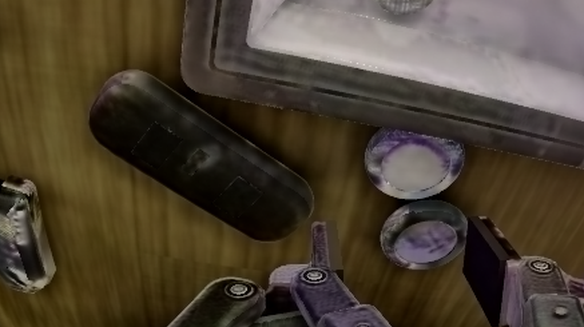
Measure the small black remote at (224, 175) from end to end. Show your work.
True size ≈ 9.0 cm
Edges: (98, 92), (300, 226)
Apparent size = √((300 - 98)² + (226 - 92)²) = 242 px
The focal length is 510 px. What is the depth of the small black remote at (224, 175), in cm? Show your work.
Distance = focal length · true size / apparent size = 510 · 9.0 / 242 = 19.0 cm
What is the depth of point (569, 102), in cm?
15.1
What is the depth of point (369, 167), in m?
0.184
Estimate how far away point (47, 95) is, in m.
0.181
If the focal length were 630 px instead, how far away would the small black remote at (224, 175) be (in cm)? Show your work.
Distance = focal length · true size / apparent size = 630 · 9.0 / 242 = 23.4 cm
